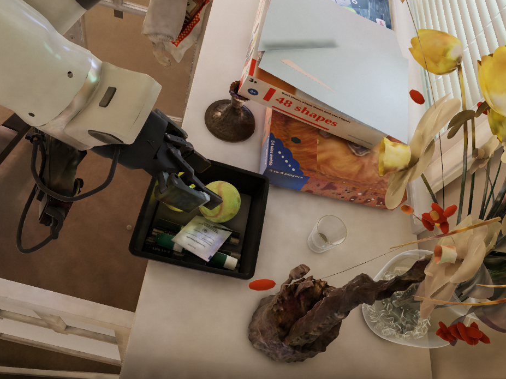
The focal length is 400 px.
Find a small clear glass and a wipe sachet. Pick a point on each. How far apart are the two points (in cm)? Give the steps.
Small clear glass: at (328, 232), depth ≈ 66.0 cm
Wipe sachet: at (209, 241), depth ≈ 58.0 cm
Difference across the image ≈ 18.1 cm
Depth difference = 66.0 - 58.0 = 8.0 cm
Distance = sqrt(difference across the image^2 + depth difference^2) = sqrt(18.1^2 + 8.0^2) = 19.8 cm
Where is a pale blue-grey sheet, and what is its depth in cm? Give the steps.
Pixel: (334, 50)
Edges: (266, 15), (408, 92)
Span in pixels = sqrt((408 - 266)^2 + (92 - 15)^2) = 162 px
Real span ≈ 29.5 cm
Depth = focal length * real span / span in pixels = 400 * 29.5 / 162 = 72.8 cm
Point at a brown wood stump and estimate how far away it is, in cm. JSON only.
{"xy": [280, 314], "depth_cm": 50.7}
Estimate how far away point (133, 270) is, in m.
1.567
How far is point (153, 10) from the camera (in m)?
1.191
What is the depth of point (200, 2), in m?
1.214
